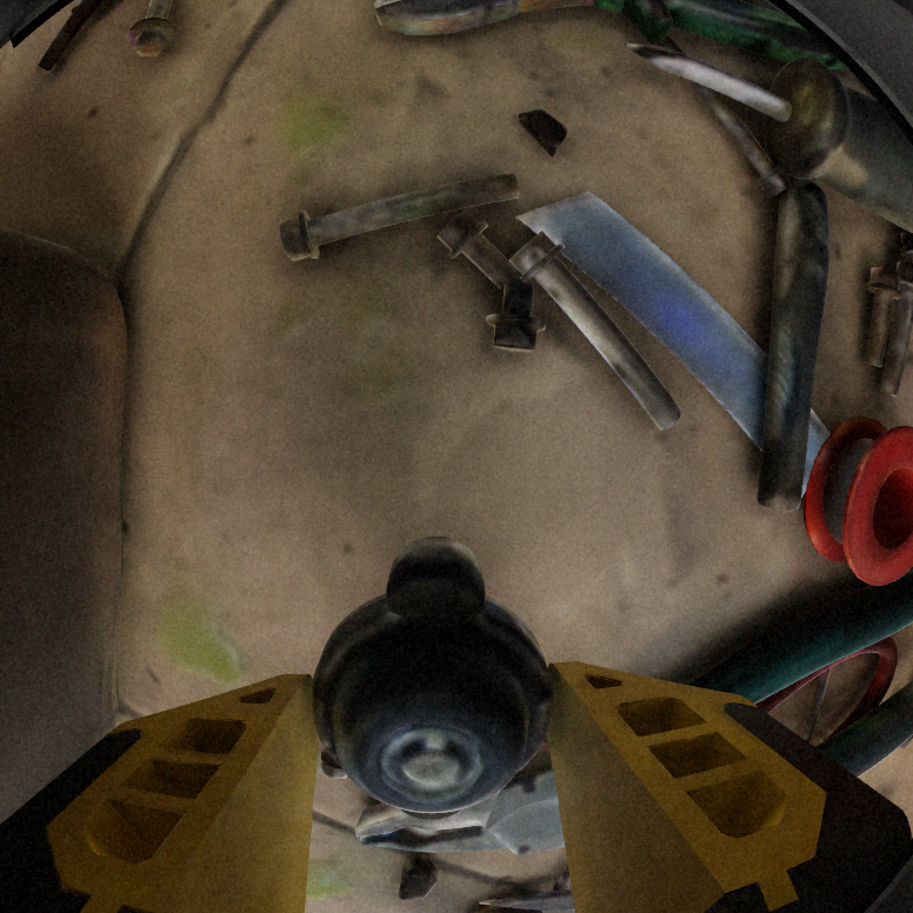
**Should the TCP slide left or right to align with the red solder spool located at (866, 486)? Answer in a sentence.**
To bring the tool in line with the red solder spool located at (866, 486), nudge it right.

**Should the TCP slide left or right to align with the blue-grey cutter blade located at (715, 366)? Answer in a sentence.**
To bring the tool in line with the blue-grey cutter blade located at (715, 366), nudge it right.

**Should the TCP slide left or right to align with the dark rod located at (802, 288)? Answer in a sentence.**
To bring the tool in line with the dark rod located at (802, 288), nudge it right.

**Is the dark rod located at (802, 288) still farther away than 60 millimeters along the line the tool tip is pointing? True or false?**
false

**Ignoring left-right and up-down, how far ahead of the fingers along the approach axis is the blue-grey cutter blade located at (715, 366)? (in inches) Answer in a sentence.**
Only counting the approach direction, the blue-grey cutter blade located at (715, 366) is forward of the fingertip plane by 1.4 inches.

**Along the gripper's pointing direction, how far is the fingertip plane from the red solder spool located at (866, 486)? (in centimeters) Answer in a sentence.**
The fingertips would draw even with the red solder spool located at (866, 486) after a forward move of 1.0 centimeters.

